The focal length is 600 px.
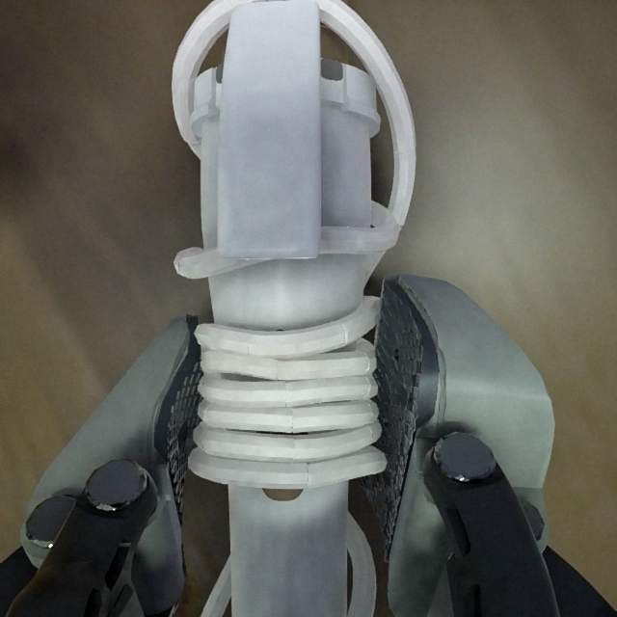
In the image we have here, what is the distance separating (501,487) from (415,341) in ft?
0.084

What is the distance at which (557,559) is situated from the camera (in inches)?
3.47

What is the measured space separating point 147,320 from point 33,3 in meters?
0.088

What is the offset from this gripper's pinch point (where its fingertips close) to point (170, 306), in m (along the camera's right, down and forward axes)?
(-0.033, -0.004, 0.031)

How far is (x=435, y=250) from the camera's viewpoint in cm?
15.7

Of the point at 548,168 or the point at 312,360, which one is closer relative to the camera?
the point at 312,360

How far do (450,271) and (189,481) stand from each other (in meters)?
0.093

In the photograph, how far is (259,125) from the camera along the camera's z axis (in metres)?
0.091

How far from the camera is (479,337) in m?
0.089

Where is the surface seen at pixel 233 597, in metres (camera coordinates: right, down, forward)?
(-0.015, 0.058, 0.119)

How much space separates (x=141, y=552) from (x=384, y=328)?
0.171ft

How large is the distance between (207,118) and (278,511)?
0.244 feet

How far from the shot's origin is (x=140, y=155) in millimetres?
159

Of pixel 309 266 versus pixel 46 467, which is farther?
pixel 46 467

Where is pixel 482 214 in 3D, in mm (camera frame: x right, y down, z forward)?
(45, -24, 155)

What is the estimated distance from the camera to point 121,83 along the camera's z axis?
0.157 meters

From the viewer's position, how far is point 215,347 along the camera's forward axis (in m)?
0.104

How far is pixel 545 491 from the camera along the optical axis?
0.531ft

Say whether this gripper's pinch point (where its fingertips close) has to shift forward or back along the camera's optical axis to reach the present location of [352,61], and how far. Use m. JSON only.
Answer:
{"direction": "forward", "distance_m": 0.021}

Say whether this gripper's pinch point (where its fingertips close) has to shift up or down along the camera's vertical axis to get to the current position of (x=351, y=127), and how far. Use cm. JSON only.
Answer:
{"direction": "up", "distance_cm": 3.7}

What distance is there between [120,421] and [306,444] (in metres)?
0.032

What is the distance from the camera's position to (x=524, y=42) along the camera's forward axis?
0.150m

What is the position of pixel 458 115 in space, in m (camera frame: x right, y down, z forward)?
(0.038, -0.050, 0.153)

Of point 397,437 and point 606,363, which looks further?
point 606,363

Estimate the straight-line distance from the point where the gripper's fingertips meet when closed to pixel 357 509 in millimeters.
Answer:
65
